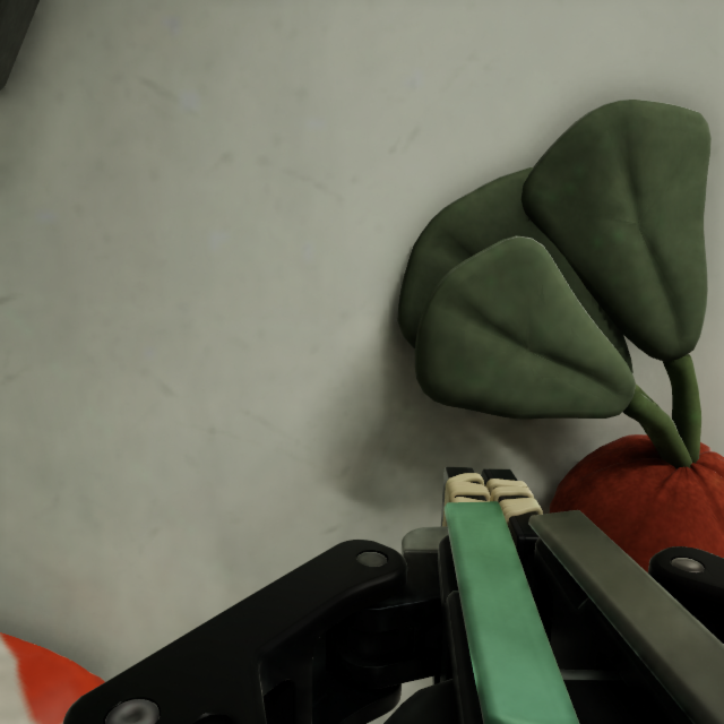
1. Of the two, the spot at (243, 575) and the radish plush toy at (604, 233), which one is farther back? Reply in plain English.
The spot at (243, 575) is deeper.
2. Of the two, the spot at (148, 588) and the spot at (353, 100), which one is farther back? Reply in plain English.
The spot at (148, 588) is deeper.
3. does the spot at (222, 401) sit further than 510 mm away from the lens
No.
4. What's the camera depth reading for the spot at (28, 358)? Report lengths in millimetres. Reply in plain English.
Approximately 206 mm.
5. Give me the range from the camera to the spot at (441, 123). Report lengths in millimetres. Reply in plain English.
Depth: 206 mm.
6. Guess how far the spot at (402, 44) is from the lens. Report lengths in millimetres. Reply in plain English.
Looks like 196 mm.
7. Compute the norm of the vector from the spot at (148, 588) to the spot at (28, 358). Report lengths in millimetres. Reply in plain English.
The distance is about 93 mm.
